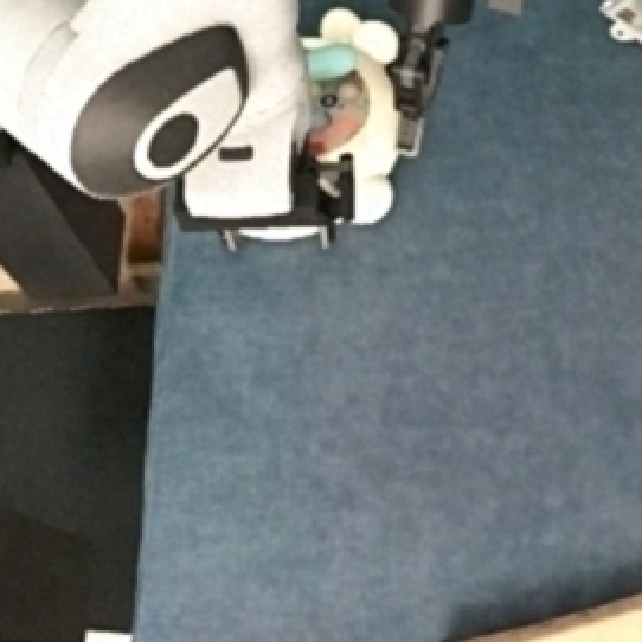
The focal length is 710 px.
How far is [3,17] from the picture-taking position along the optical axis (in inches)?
12.66

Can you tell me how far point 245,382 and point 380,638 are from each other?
0.23 meters

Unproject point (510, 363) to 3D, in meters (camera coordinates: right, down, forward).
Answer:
(0.153, 0.035, 0.557)

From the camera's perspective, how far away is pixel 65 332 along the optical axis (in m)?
1.19

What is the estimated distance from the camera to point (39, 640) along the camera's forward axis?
2.159 feet

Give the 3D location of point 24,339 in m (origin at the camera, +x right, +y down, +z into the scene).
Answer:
(-0.529, 0.039, 1.189)

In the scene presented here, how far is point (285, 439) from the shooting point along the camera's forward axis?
1.785 feet

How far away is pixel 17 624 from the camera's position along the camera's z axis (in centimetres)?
61.6

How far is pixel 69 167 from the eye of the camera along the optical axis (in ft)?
1.04

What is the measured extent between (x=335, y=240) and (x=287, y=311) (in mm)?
78

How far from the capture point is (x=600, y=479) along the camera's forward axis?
20.16 inches

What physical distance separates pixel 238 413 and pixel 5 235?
1.552 ft

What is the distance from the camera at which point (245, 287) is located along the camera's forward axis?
602 millimetres

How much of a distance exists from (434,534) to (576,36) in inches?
21.22

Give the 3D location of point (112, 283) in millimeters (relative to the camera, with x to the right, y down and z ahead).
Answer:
(-298, -53, 979)

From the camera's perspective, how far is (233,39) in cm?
32.9

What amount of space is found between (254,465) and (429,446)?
5.32 inches
